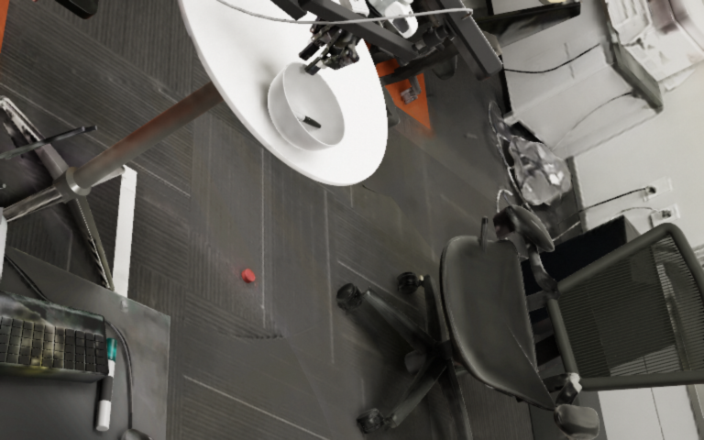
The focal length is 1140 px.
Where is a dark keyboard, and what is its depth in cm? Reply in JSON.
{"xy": [27, 350], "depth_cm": 132.8}
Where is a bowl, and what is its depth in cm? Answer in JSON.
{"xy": [290, 87], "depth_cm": 211.8}
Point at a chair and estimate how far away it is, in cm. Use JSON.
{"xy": [619, 337], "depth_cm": 319.9}
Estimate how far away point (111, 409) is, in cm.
144.1
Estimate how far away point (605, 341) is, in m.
3.21
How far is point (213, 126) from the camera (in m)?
3.21
